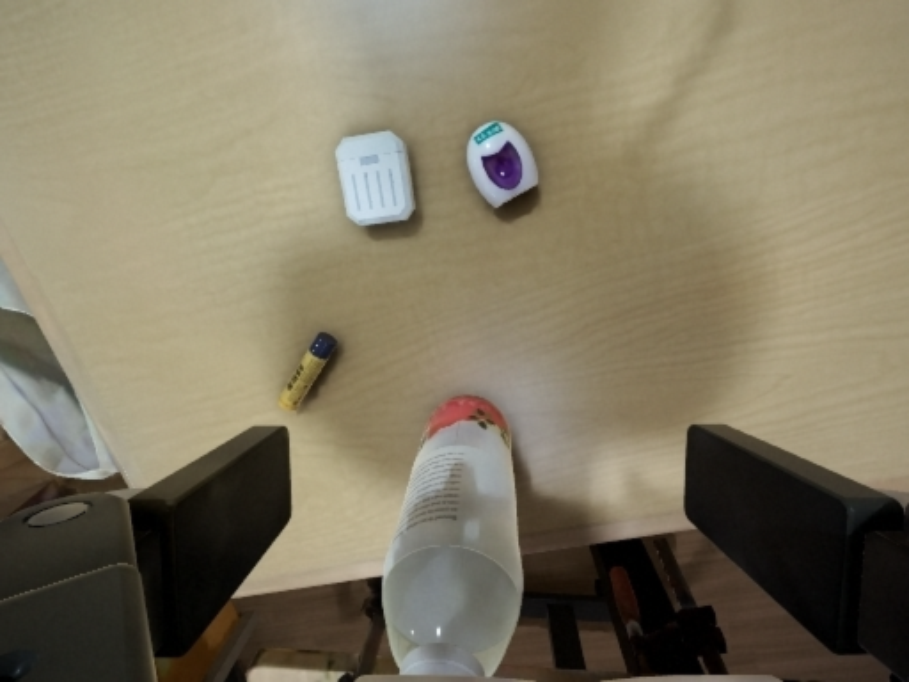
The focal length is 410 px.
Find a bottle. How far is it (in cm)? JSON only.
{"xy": [464, 581], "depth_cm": 16.2}
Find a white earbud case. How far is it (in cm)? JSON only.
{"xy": [386, 173], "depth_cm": 25.8}
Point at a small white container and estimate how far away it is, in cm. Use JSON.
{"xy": [513, 167], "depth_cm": 25.1}
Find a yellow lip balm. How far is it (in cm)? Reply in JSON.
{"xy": [295, 393], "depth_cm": 31.4}
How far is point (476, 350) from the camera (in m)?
0.309
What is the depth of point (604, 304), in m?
0.292
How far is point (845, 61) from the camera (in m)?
0.240
